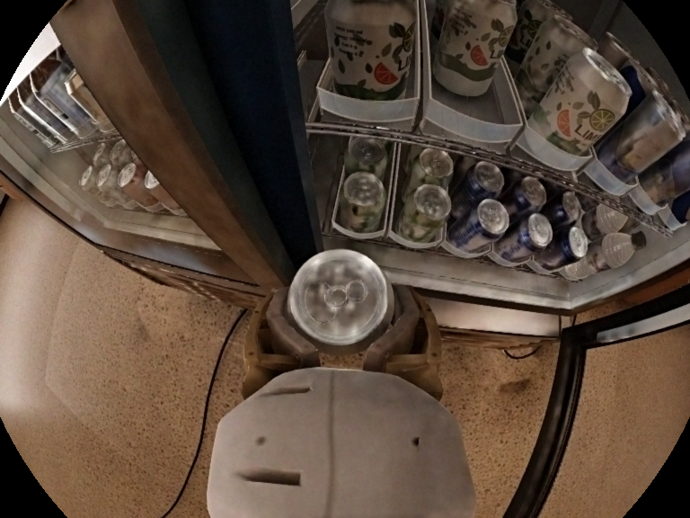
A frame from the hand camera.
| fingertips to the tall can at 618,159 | 30.8 centimetres |
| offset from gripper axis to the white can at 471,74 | right: 12.4 centimetres, up: 19.0 centimetres |
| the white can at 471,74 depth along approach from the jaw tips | 7.9 centimetres |
